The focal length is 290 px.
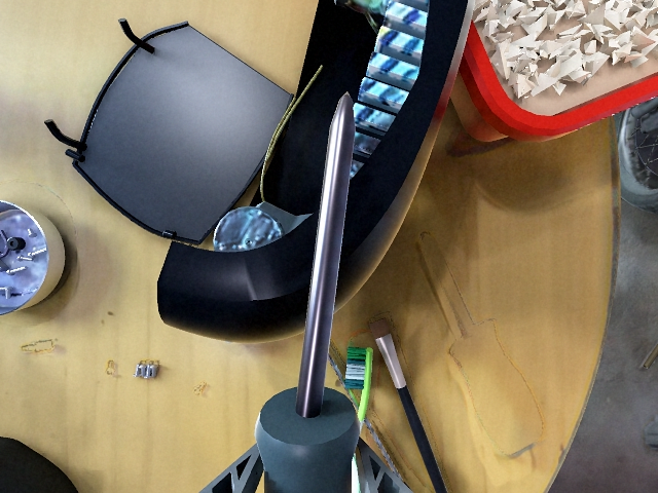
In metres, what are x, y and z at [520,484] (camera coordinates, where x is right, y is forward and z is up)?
(0.158, 0.243, -0.197)

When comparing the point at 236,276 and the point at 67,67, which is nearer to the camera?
the point at 236,276

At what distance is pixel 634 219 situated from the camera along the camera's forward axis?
3.308 ft

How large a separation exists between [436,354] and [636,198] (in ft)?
3.448

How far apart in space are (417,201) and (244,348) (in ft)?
0.619

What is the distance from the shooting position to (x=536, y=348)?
9.68 inches

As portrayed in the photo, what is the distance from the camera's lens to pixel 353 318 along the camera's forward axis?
0.801ft

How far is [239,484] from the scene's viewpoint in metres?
0.074

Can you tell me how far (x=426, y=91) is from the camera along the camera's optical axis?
12.8cm

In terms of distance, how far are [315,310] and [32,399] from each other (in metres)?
0.301

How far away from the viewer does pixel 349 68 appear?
0.799 ft

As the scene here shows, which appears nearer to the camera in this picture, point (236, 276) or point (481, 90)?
point (236, 276)

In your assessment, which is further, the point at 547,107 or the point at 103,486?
the point at 103,486

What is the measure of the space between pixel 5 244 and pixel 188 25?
229 mm

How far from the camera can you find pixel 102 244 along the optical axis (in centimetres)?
24.2

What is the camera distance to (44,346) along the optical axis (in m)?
0.240

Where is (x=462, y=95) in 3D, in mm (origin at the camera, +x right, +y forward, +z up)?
(100, 222, 114)
